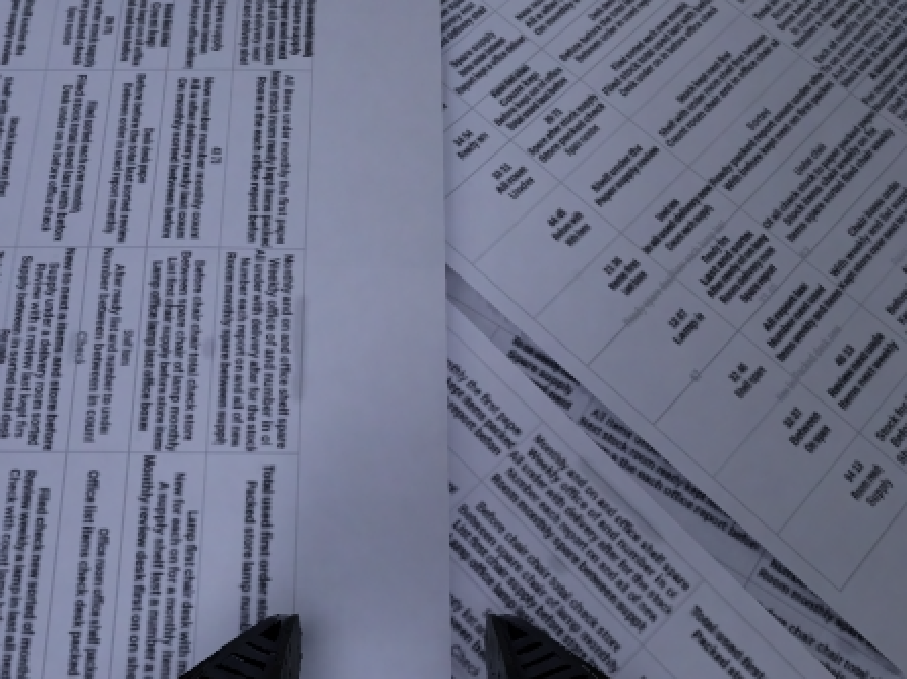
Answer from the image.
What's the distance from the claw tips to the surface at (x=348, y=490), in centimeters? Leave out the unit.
2.9
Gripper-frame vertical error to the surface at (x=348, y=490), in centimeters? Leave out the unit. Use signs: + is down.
-1.0
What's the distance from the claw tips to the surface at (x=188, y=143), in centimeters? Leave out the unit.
11.2
